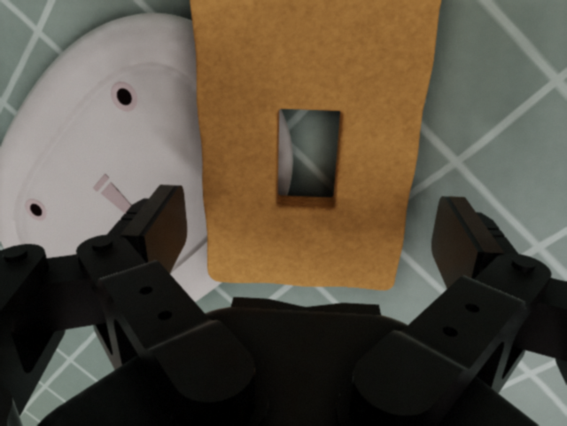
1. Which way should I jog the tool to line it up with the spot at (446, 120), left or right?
The spot at (446, 120)? right.
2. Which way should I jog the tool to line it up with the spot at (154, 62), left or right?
The spot at (154, 62)? left.
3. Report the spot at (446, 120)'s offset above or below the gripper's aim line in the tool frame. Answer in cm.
The TCP, moving up or down in gripper coordinates to center on the spot at (446, 120), needs to go 2.9 cm up.
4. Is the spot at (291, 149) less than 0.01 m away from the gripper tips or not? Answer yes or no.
No
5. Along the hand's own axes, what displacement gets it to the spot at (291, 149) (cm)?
Go 0.7 cm to the left, 1.6 cm up and 1.7 cm forward.
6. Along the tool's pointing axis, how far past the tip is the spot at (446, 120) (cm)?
1.1 cm from the fingertips.
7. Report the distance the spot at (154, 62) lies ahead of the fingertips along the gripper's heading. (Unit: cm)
2.0 cm from the fingertips.
